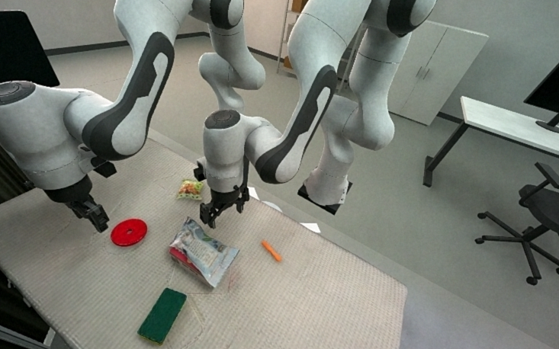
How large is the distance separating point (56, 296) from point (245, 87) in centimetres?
82.3

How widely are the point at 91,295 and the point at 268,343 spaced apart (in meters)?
0.457

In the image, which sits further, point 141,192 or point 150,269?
point 141,192

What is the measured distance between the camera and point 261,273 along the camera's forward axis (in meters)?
0.673

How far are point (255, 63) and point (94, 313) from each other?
0.870m

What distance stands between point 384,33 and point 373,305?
0.711 metres

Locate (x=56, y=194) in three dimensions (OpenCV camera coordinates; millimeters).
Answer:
(-440, 40, 445)

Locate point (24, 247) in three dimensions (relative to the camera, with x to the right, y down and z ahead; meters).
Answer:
(-0.705, 0.200, 0.619)

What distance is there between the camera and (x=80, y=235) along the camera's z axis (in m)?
0.667

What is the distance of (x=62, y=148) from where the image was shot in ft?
1.333

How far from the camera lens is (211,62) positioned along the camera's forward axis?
0.823 m

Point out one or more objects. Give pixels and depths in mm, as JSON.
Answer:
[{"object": "green snack bag", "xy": [188, 187], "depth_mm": 853}, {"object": "red round disc", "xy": [118, 234], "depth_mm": 678}]

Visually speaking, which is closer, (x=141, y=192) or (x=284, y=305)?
(x=284, y=305)

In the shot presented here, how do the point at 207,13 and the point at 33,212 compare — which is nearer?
the point at 207,13

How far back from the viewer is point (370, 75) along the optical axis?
1.890ft

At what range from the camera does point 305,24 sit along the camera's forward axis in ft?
1.350

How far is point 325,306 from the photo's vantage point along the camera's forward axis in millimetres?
632

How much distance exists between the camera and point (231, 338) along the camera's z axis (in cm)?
54.3
